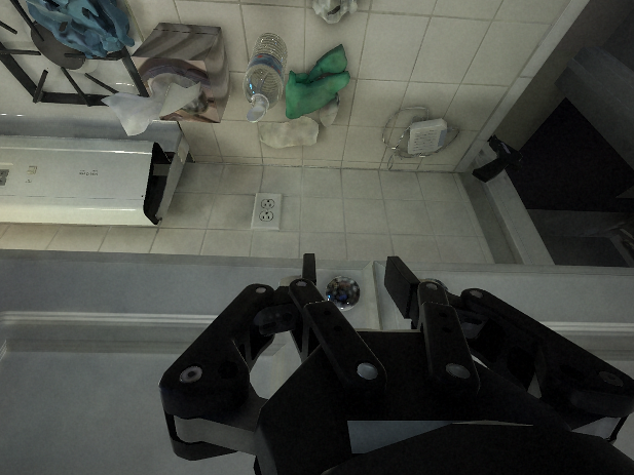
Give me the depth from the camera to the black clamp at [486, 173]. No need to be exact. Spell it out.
sixty-four centimetres
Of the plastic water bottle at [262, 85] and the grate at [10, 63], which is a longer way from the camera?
the grate
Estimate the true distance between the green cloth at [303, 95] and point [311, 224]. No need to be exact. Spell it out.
twenty-eight centimetres
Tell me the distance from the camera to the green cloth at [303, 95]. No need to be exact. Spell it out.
fifty-four centimetres
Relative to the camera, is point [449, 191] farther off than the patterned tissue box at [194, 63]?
yes
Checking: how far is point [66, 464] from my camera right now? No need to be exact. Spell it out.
sixteen centimetres
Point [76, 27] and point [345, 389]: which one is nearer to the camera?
point [345, 389]
